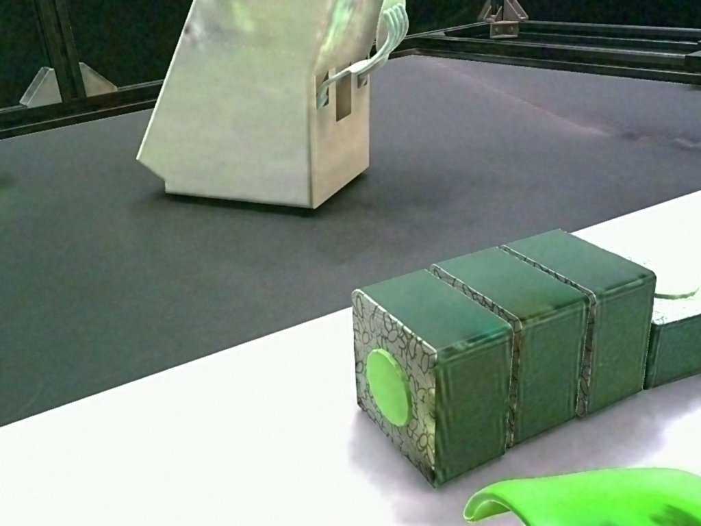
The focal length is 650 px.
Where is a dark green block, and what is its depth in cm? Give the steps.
Position in the image: (420, 331)
Endpoints: (430, 273), (440, 485)
Apparent span = √((440 − 430)² + (485 − 273)²) = 212 px
Physical span ≈ 5.0 cm
Distance = focal length × physical span ÷ apparent span = 650 × 5.0 ÷ 212 = 15.3 cm
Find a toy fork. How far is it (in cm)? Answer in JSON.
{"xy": [400, 31], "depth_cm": 27.7}
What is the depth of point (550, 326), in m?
0.148
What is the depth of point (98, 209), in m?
0.349
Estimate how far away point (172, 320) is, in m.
0.239
